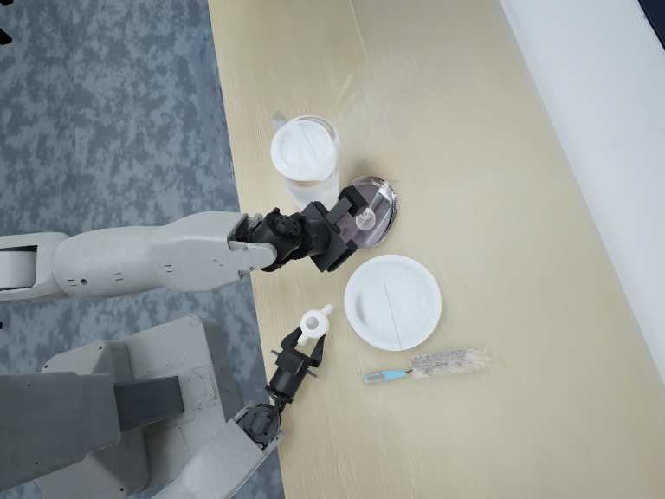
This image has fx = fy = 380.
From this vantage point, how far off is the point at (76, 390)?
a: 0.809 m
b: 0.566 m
a
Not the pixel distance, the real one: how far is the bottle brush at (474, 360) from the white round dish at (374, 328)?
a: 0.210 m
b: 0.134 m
a
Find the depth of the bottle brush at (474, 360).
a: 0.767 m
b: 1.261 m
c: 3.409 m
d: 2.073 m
a
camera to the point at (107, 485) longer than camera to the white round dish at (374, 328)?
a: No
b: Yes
b
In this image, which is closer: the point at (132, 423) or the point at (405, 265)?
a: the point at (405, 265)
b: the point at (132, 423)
a
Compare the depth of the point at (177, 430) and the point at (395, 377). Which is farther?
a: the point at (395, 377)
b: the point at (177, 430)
b
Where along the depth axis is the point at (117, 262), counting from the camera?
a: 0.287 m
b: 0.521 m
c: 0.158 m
b
